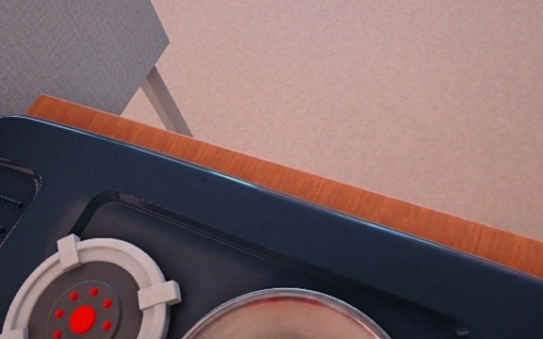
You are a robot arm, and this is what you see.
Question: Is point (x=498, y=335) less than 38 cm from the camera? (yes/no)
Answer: yes

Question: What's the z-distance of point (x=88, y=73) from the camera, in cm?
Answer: 42.4 cm

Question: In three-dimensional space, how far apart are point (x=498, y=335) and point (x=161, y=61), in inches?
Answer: 52.3 in

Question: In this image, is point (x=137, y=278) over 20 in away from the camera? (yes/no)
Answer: no

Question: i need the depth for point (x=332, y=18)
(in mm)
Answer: 1368 mm

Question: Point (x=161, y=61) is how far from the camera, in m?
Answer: 1.394 m

